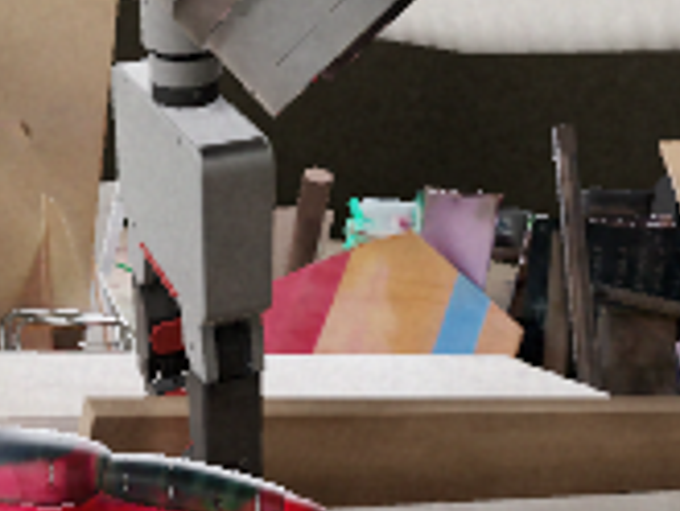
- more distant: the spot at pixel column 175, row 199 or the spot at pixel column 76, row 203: spot at pixel column 76, row 203
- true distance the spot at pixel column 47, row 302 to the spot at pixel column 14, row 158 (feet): 1.3
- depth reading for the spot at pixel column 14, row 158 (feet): 8.3
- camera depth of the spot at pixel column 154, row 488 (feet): 1.7
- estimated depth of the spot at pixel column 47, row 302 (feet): 8.7
